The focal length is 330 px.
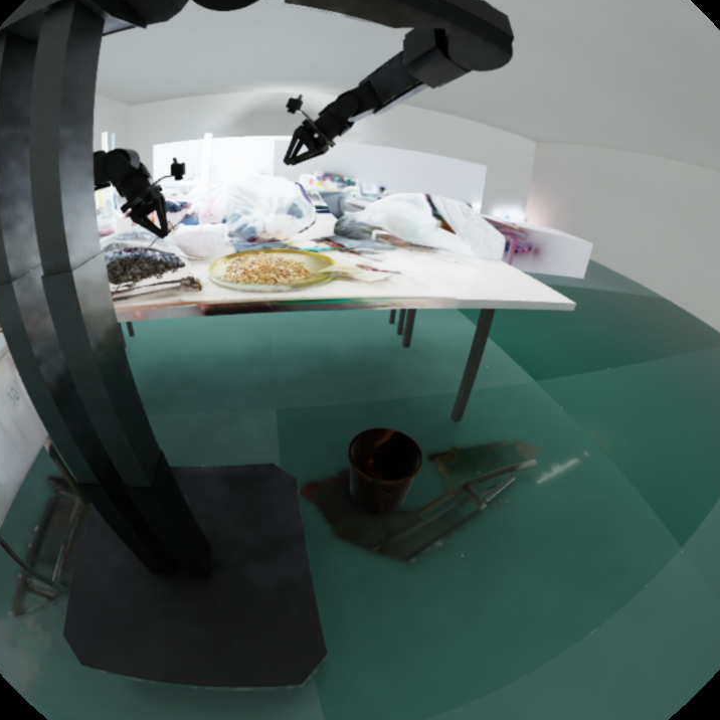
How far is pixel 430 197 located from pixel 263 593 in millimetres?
1407

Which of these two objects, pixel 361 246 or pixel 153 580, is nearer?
pixel 153 580

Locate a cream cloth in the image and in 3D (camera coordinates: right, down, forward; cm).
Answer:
(344, 267), at (-3.9, -23.0, 80.9)

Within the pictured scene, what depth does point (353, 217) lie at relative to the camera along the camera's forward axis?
121.0cm

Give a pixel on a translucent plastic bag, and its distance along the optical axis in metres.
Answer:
(251, 214), 1.006 metres

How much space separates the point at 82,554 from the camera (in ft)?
1.713

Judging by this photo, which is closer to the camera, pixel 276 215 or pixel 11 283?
pixel 11 283

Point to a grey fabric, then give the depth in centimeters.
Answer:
(387, 247), 110.6 centimeters

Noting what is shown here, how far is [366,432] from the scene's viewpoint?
3.615 feet

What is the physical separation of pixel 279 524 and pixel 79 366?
61.5 centimetres

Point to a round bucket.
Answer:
(400, 461)

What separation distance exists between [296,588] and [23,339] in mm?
677

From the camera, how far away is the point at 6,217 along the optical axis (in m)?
0.181

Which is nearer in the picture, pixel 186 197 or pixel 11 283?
pixel 11 283

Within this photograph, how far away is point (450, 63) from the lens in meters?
0.360

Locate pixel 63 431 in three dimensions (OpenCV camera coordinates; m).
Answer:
(-0.400, 0.101, 0.317)

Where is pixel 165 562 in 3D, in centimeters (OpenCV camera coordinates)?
(-42.4, 44.8, 54.8)

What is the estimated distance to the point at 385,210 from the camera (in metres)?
1.113

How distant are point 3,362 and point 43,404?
1.741 ft

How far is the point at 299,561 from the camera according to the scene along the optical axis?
65.7cm

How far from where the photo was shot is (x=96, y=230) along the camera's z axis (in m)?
0.270
